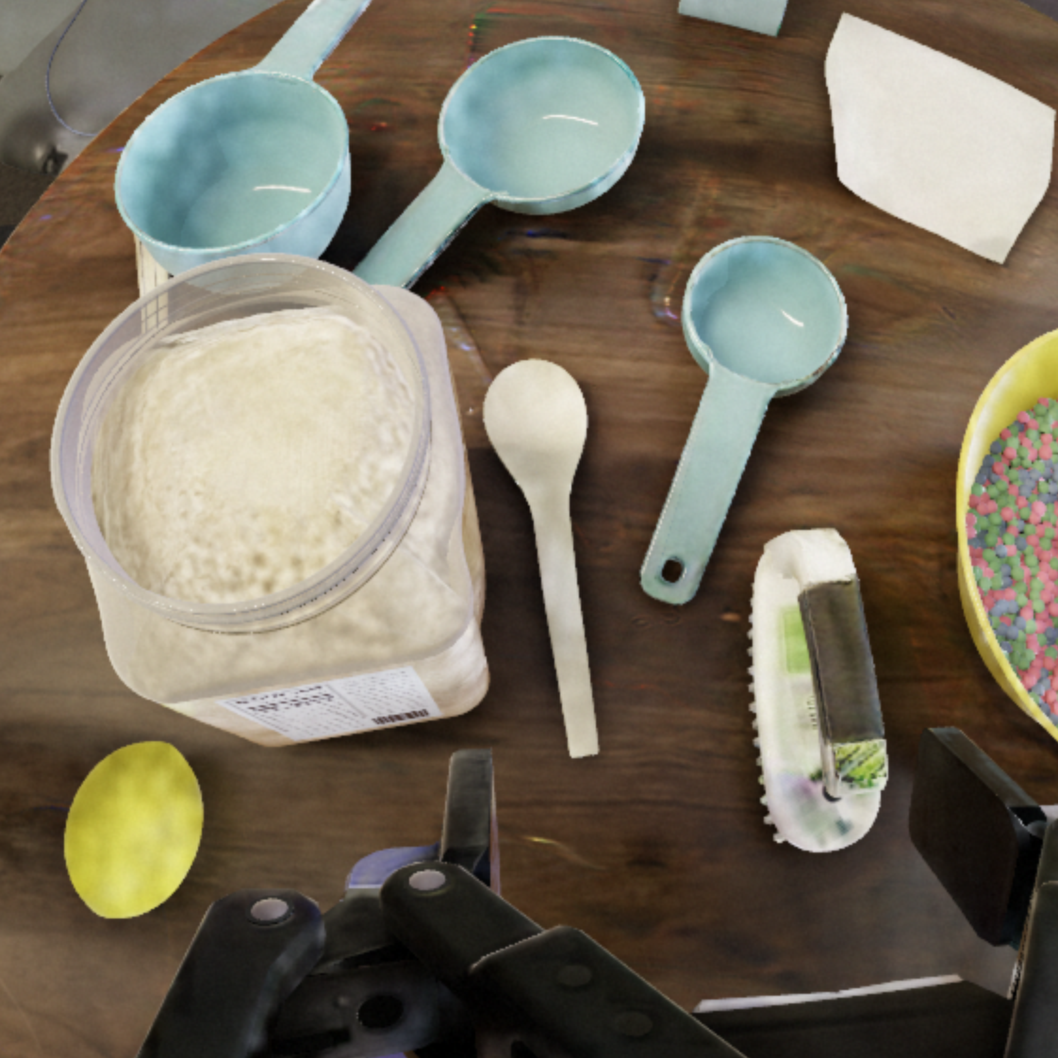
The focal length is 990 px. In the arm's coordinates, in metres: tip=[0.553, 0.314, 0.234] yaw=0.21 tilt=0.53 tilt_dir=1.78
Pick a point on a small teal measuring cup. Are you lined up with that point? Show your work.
Small teal measuring cup: at (749, 321)
Spot straight below the gripper: (617, 809)
Offset right in the image ≈ 0.062 m
Offset up in the image ≈ 0.185 m
Image right, in the arm's axes = (cos(yaw), sin(yaw)) = (cos(0.21), sin(0.21)) = (0.978, 0.208)
Image up, in the arm's axes = (-sin(yaw), cos(yaw)) = (-0.208, 0.978)
Move = offset right * image right + offset up * image up = 0.062 * (0.978, 0.208) + 0.185 * (-0.208, 0.978) = (0.022, 0.194) m
New position = tip + move = (0.553, 0.314) + (0.022, 0.194) = (0.575, 0.508) m
Length of the move = sqrt(0.022^2 + 0.194^2) = 0.195 m
Lined up (within 0.02 m)? 0.195 >= 0.02, so no
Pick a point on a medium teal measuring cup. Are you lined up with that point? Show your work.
Medium teal measuring cup: at (553, 95)
Spot straight below the gripper: (617, 809)
Offset right in the image ≈ -0.013 m
Offset up in the image ≈ 0.296 m
Image right, in the arm's axes = (cos(yaw), sin(yaw)) = (cos(0.21), sin(0.21)) = (0.978, 0.208)
Image up, in the arm's axes = (-sin(yaw), cos(yaw)) = (-0.208, 0.978)
Move = offset right * image right + offset up * image up = -0.013 * (0.978, 0.208) + 0.296 * (-0.208, 0.978) = (-0.074, 0.287) m
New position = tip + move = (0.553, 0.314) + (-0.074, 0.287) = (0.479, 0.601) m
Length of the move = sqrt((-0.074)^2 + 0.287^2) = 0.296 m
Lined up (within 0.02 m)? 0.296 >= 0.02, so no
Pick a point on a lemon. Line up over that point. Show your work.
Lemon: at (119, 834)
Spot straight below the gripper: (617, 809)
Offset right in the image ≈ -0.160 m
Offset up in the image ≈ -0.007 m
Image right, in the arm's axes = (cos(yaw), sin(yaw)) = (cos(0.21), sin(0.21)) = (0.978, 0.208)
Image up, in the arm's axes = (-sin(yaw), cos(yaw)) = (-0.208, 0.978)
Move = offset right * image right + offset up * image up = -0.160 * (0.978, 0.208) + (-0.007) * (-0.208, 0.978) = (-0.155, -0.040) m
New position = tip + move = (0.553, 0.314) + (-0.155, -0.040) = (0.398, 0.274) m
Length of the move = sqrt((-0.155)^2 + (-0.040)^2) = 0.160 m
Lined up already (within 0.02 m)? 0.160 >= 0.02, so no
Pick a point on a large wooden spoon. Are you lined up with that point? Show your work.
Large wooden spoon: at (523, 398)
Spot straight below the gripper: (617, 809)
Offset right in the image ≈ -0.028 m
Offset up in the image ≈ 0.152 m
Image right, in the arm's axes = (cos(yaw), sin(yaw)) = (cos(0.21), sin(0.21)) = (0.978, 0.208)
Image up, in the arm's axes = (-sin(yaw), cos(yaw)) = (-0.208, 0.978)
Move = offset right * image right + offset up * image up = -0.028 * (0.978, 0.208) + 0.152 * (-0.208, 0.978) = (-0.059, 0.143) m
New position = tip + move = (0.553, 0.314) + (-0.059, 0.143) = (0.494, 0.457) m
Length of the move = sqrt((-0.059)^2 + 0.143^2) = 0.155 m
Lined up (within 0.02 m)? 0.155 >= 0.02, so no
